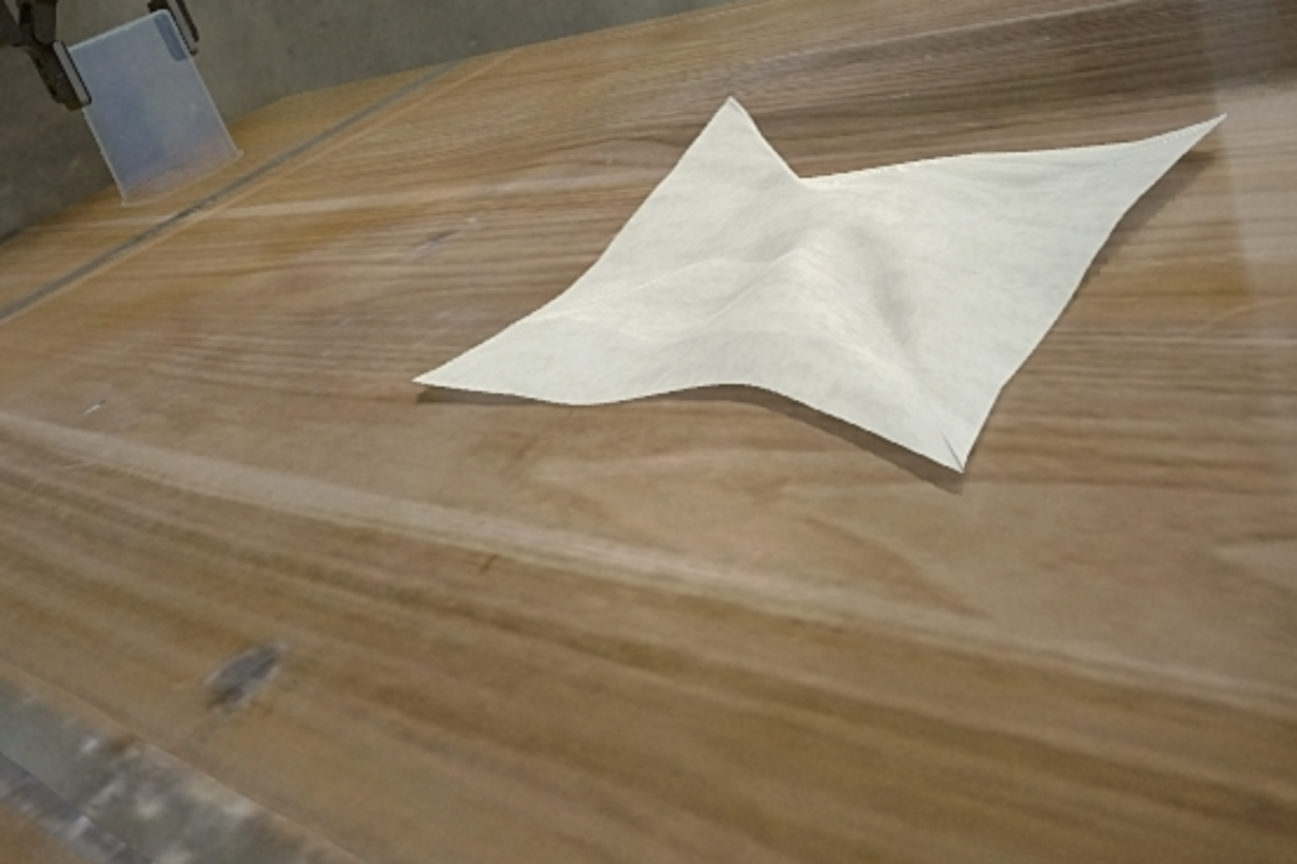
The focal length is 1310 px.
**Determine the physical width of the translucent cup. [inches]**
~2.7in.

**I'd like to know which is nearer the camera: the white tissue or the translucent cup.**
The white tissue.

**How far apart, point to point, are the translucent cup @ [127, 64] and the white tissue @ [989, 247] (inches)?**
~22.4in.

